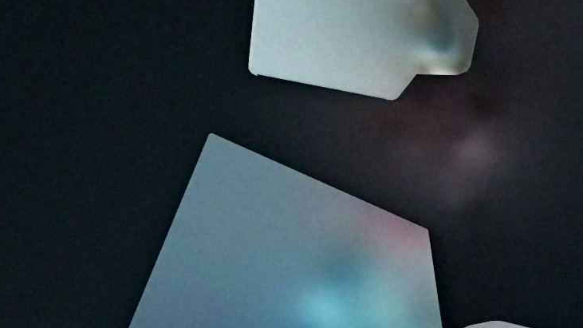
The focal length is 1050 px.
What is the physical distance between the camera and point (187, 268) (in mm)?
168

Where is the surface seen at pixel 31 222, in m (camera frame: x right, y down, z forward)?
(-0.044, 0.010, 0.178)

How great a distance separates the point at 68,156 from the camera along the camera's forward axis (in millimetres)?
184

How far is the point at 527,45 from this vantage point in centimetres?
18.7

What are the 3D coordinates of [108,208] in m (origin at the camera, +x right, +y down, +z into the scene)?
(-0.031, 0.008, 0.178)

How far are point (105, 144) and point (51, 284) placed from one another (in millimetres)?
27

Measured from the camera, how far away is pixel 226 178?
175mm

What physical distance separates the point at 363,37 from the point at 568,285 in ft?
0.16

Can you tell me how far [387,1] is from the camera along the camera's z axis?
0.518 ft

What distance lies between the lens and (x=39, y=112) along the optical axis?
0.19 m

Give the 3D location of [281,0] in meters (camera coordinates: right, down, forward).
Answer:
(-0.002, -0.026, 0.164)

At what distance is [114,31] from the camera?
0.640ft

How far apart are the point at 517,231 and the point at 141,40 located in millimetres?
76

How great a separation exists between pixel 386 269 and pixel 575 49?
0.178ft

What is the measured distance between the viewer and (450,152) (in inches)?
7.02

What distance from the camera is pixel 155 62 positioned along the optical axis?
0.628ft

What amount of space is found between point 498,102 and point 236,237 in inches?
2.01
